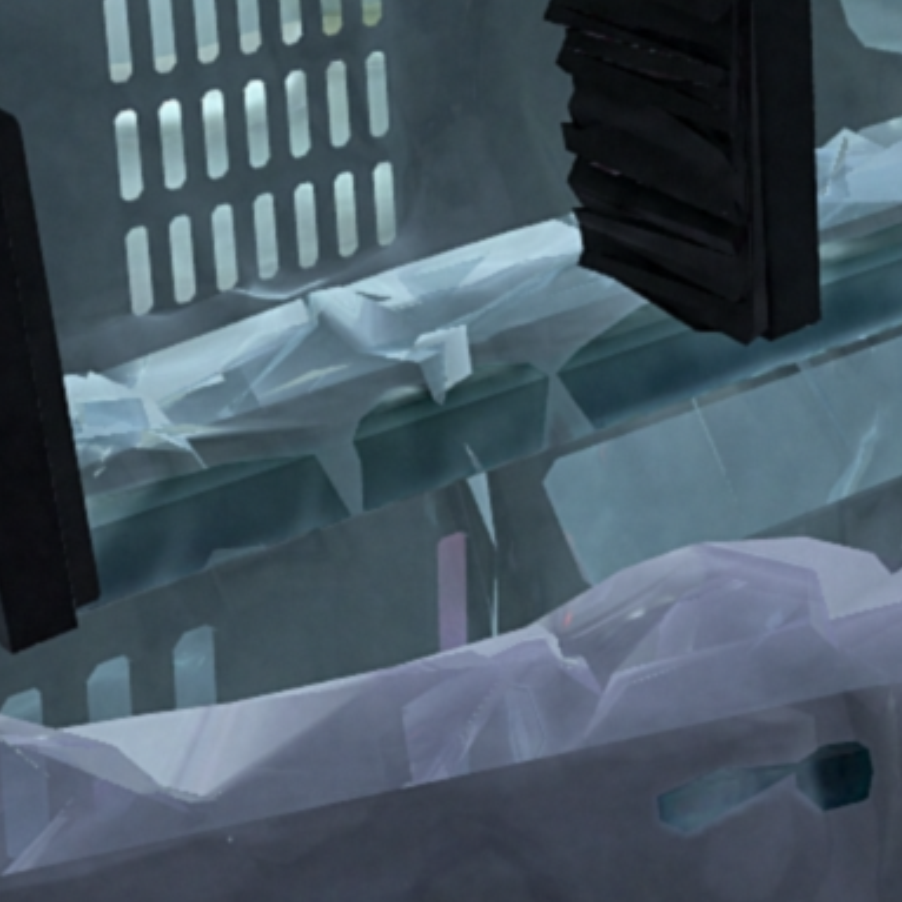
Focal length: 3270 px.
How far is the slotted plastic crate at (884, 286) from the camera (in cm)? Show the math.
Real size ≈ 1.6 cm
Opposite edges: (844, 240), (877, 334)
Size in pixels = √((877 - 844)² + (334 - 240)²) = 100 px
Depth = focal length × real size / size in pixels = 3270 × 1.6 / 100 = 52.3 cm
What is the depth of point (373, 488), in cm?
46.0
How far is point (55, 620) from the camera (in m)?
0.283
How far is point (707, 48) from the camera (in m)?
0.314
